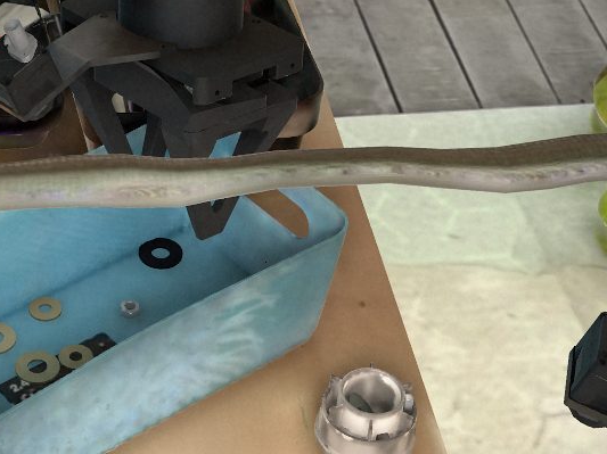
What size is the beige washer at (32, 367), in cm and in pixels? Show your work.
Real size ≈ 2.3 cm
Endpoints: (14, 367), (60, 367)
Size in pixels = 60 − 14 = 46 px
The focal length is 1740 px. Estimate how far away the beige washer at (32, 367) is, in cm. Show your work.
Depth = focal length × real size ÷ size in pixels = 1740 × 2.3 ÷ 46 = 87.0 cm
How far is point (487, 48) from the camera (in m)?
2.493
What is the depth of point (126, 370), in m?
0.805
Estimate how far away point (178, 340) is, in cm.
82.0
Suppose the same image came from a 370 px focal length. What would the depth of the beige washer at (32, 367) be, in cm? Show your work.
Depth = focal length × real size ÷ size in pixels = 370 × 2.3 ÷ 46 = 18.5 cm
